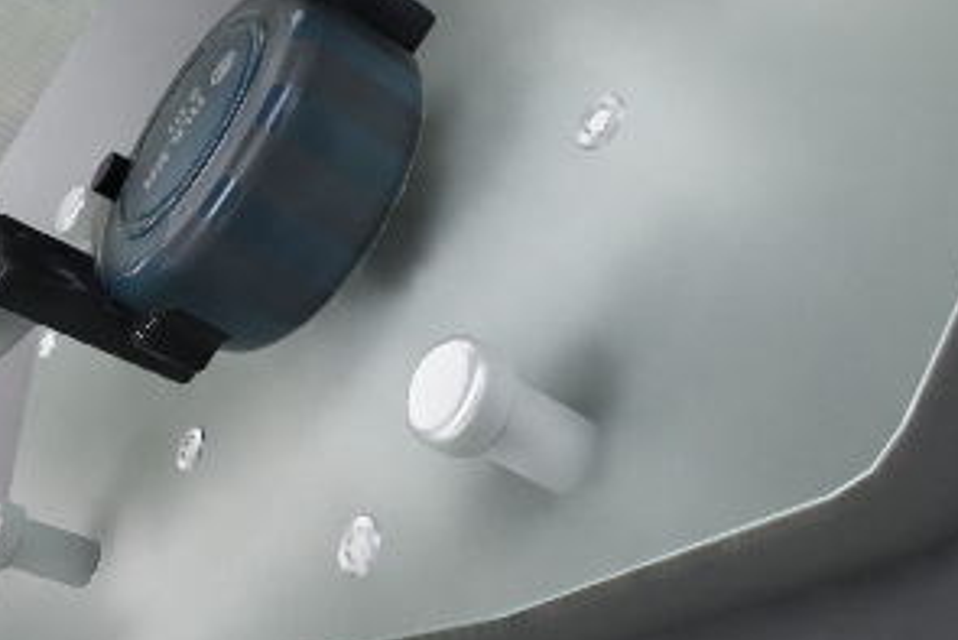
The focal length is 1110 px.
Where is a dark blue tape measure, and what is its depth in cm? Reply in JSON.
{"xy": [284, 76], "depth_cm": 15.6}
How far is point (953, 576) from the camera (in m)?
0.11
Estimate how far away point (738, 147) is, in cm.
13.4
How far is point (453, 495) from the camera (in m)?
0.15
